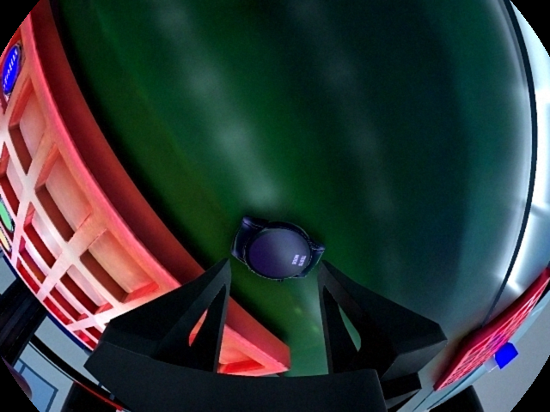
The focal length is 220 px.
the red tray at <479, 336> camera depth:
8.4 inches
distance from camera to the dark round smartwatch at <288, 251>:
4.9 inches
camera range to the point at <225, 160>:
4.4 inches
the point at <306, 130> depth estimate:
4.2 inches
